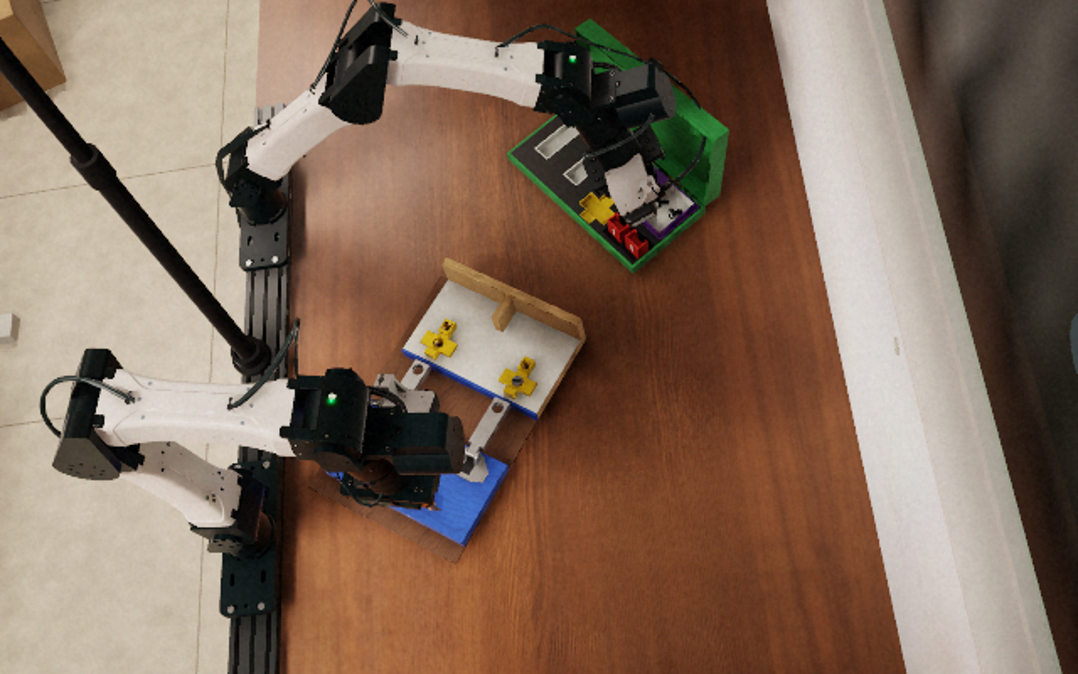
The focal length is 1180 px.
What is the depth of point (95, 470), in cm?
114.5
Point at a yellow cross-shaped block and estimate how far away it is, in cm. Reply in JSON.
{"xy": [506, 378], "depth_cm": 153.2}
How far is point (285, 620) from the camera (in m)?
1.460
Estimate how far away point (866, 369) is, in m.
1.339
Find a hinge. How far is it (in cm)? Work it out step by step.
Pixel: (492, 420)
Endpoints: (468, 481), (501, 399)
Size in pixels = √((501 - 468)² + (481 - 399)²) = 88 px
Physical size ≈ 11.4 cm
Depth = focal length · physical size / size in pixels = 1180 · 11.4 / 88 = 152.9 cm
